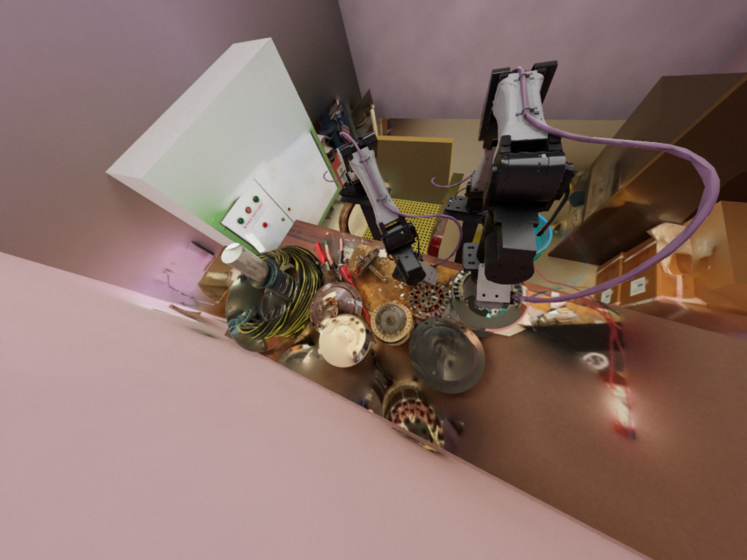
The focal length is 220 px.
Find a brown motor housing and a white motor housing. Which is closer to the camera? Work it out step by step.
Brown motor housing: pixel (328, 294), depth ≈ 75.7 cm
White motor housing: pixel (336, 335), depth ≈ 65.7 cm
Depths: 65.7 < 75.7
Closer to the camera: white motor housing
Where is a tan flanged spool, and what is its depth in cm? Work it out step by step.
Position in the image: (391, 314)
Opposite edges: (385, 343), (398, 303)
Span in the image = √((398 - 385)² + (343 - 303)²) = 42 px
True span ≈ 12.4 cm
Depth = focal length · true span / span in the image = 220 · 12.4 / 42 = 65.0 cm
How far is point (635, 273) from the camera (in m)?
0.202
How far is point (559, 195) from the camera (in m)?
0.273
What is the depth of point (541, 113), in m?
0.297
